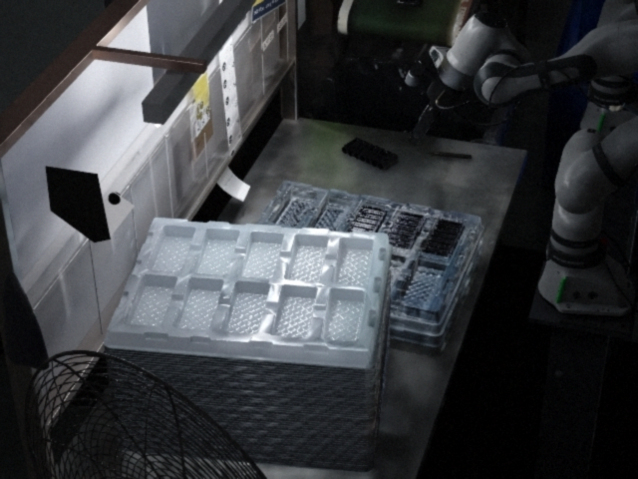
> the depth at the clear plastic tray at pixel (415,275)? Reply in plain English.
Roughly 302 cm.
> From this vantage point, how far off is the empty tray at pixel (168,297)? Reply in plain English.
Estimated at 266 cm.
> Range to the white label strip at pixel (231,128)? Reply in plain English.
Maybe 325 cm.
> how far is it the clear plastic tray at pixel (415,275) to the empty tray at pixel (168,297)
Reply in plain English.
My estimate is 65 cm.
